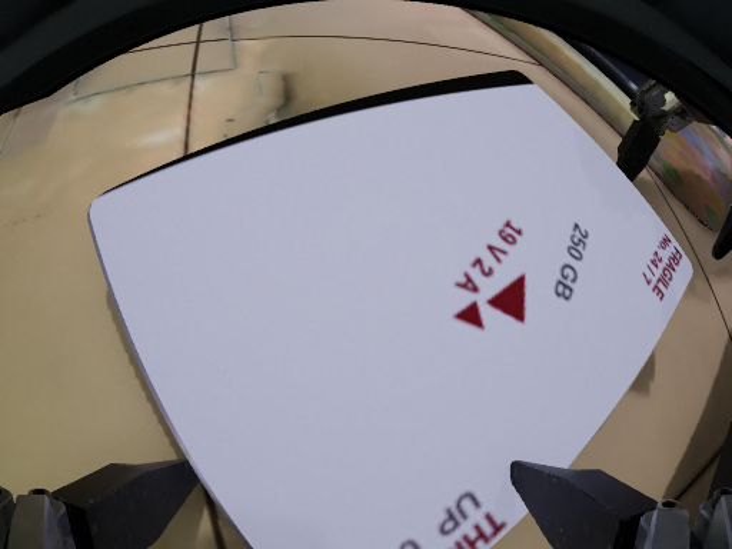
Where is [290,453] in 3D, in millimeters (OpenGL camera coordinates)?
(-21, -51, -98)

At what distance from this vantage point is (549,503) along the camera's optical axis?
7.7 centimetres

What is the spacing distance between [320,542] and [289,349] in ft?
0.193

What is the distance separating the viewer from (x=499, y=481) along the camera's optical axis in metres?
0.105

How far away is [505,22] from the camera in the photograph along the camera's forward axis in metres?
0.362

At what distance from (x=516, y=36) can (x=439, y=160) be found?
1.108 ft

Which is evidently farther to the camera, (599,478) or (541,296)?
(541,296)

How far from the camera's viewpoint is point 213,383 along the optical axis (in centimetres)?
10.2

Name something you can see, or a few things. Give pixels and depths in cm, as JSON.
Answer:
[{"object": "white rectangular slab", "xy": [300, 356], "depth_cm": 11.1}]

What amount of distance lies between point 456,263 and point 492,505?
8.6 centimetres

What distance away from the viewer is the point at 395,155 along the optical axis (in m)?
0.155

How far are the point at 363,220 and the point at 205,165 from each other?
6.6cm

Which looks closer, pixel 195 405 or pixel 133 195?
pixel 195 405

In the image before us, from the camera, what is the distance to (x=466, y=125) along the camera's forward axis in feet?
0.578

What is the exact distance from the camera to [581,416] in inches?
4.70

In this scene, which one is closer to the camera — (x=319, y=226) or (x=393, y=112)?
(x=319, y=226)

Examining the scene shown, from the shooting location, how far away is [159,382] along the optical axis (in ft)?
0.322

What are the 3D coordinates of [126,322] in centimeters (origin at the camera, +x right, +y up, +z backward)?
(-7.6, -1.5, -10.3)
